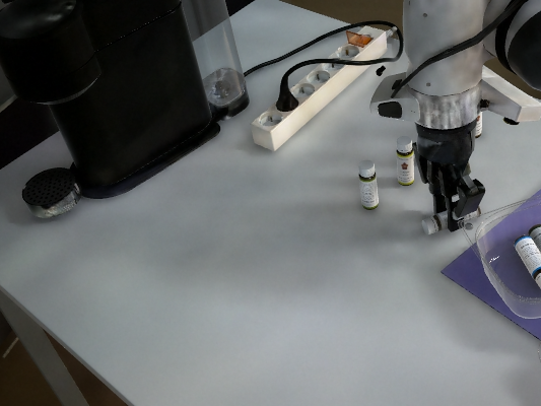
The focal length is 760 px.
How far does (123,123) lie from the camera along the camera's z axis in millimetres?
1159

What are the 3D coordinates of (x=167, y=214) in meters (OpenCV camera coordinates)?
(-0.155, 0.018, 1.152)

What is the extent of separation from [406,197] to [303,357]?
11.93 inches

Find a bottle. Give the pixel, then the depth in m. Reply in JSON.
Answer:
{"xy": [539, 240], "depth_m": 0.964}

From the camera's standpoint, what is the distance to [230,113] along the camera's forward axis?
1295 millimetres

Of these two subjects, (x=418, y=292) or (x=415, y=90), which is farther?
(x=418, y=292)

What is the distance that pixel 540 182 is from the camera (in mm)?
1073

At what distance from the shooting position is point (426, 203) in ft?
3.543

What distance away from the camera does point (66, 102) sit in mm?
1094

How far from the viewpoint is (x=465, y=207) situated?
37.35 inches

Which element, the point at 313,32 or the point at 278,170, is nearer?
the point at 278,170

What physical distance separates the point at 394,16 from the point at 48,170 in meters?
1.936

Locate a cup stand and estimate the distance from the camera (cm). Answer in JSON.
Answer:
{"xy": [48, 211], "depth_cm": 116.9}

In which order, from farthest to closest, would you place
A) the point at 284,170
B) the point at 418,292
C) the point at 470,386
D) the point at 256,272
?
the point at 284,170 > the point at 256,272 > the point at 418,292 > the point at 470,386

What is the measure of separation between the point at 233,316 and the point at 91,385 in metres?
1.001

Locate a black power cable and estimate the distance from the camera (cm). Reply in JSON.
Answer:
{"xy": [373, 22], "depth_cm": 141.2}

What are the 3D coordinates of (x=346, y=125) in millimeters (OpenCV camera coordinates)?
(124, -127, 1237)

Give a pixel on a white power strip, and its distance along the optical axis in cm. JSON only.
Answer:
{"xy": [273, 135], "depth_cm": 119.7}

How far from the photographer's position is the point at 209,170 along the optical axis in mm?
1212

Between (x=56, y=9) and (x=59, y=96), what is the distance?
0.386 ft

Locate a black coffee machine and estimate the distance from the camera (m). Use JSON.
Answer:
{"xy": [123, 94], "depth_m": 1.134}

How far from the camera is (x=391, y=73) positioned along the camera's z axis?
1320mm
